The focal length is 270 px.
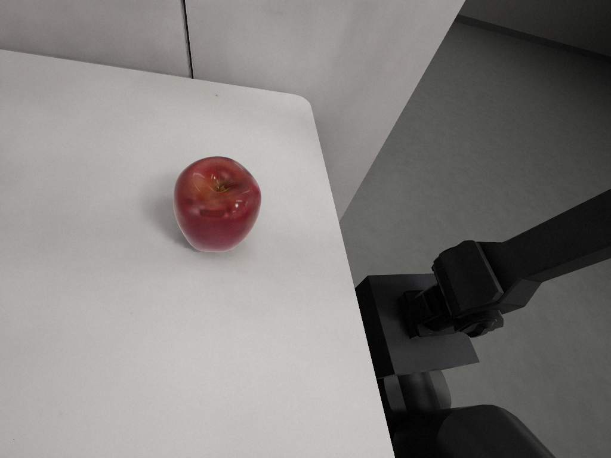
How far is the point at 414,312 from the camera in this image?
0.366 meters

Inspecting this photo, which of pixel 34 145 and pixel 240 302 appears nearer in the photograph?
pixel 240 302

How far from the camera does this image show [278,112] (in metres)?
0.429

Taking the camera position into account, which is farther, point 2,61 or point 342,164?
point 342,164

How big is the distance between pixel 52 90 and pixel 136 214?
0.232m

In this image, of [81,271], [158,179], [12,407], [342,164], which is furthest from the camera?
[342,164]

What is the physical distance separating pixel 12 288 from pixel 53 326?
0.160 feet

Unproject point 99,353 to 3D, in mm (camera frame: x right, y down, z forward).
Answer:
(-157, 94, 204)

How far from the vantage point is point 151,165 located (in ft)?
1.028

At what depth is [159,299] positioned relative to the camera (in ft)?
0.771

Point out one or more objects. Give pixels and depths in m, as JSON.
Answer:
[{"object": "red apple", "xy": [200, 200], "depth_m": 0.205}]

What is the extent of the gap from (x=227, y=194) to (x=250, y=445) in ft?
0.607

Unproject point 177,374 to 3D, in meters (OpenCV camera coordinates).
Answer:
(-0.099, 0.112, 0.208)

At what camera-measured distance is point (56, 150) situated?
11.62 inches

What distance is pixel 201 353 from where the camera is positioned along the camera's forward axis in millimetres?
219

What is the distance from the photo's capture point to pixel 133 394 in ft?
0.640

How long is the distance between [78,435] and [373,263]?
114.9 cm

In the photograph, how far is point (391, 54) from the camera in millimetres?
455
